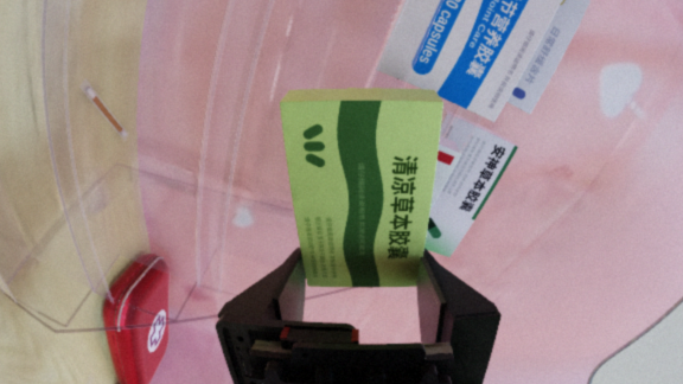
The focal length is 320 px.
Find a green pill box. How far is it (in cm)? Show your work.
Location: (365, 232)
Opposite edges: (290, 187), (433, 187)
Size in the image = 433 - 290 = 143 px
Physical size: about 7.1 cm
Distance = focal length * physical size / size in the image = 320 * 7.1 / 143 = 15.9 cm
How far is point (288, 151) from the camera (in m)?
0.145
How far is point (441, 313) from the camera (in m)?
0.135
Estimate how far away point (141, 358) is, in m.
0.290
